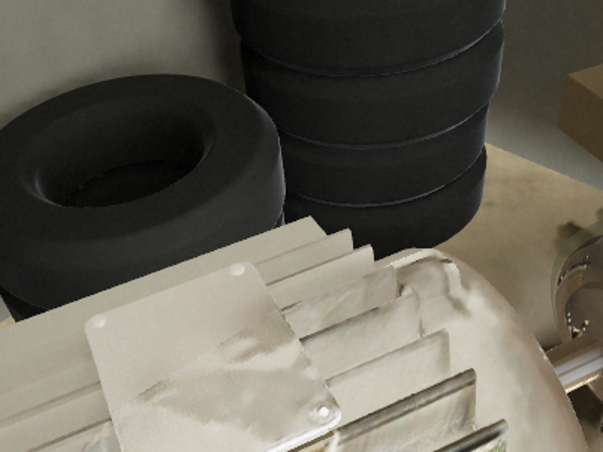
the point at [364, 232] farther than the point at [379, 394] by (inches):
72.1
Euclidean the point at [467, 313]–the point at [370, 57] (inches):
59.7
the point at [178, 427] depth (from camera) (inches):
7.2
